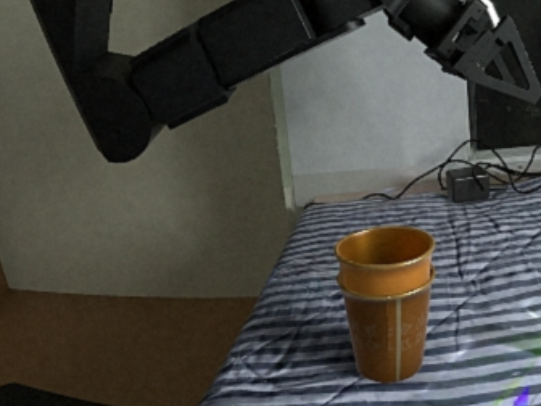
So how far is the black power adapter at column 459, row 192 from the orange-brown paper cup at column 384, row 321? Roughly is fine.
41 centimetres
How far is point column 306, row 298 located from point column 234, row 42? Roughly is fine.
27 centimetres
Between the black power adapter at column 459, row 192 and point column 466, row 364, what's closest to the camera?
Point column 466, row 364
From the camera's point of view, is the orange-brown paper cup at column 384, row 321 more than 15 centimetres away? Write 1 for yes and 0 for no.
1
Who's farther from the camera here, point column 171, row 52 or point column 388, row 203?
Point column 388, row 203
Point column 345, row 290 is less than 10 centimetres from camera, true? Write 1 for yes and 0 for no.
0
